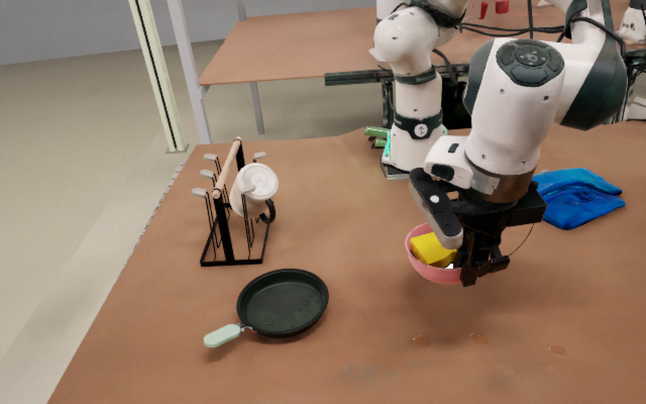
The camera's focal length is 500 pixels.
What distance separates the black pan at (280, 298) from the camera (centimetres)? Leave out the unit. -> 93.7
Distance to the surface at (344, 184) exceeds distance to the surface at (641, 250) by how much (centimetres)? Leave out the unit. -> 30.8
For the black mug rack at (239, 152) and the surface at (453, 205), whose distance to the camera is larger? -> black mug rack at (239, 152)
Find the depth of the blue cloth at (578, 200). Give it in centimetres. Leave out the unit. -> 108.5
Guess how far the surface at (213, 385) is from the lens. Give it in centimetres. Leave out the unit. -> 78.9
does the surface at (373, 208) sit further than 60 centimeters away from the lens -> Yes.
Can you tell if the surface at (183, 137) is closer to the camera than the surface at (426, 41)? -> No.
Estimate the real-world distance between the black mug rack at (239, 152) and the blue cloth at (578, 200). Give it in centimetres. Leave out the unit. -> 75.1
